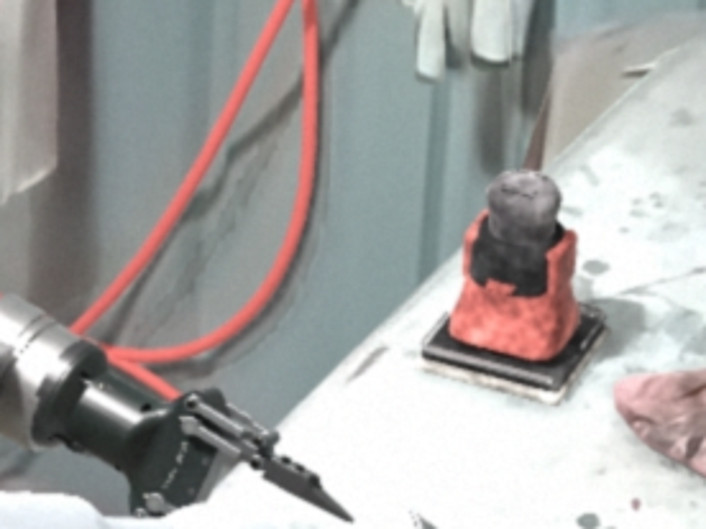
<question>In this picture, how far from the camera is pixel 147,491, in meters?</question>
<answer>Its depth is about 3.16 metres.</answer>
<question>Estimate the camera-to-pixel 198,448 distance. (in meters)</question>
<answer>3.14 metres, roughly.</answer>
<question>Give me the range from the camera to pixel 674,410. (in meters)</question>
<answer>3.55 metres from the camera.</answer>
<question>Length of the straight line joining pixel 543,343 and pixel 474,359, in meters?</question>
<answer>Roughly 0.05 metres in a straight line.</answer>
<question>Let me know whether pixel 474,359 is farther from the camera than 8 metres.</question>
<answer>no</answer>
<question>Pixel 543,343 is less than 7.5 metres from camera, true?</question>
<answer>yes</answer>
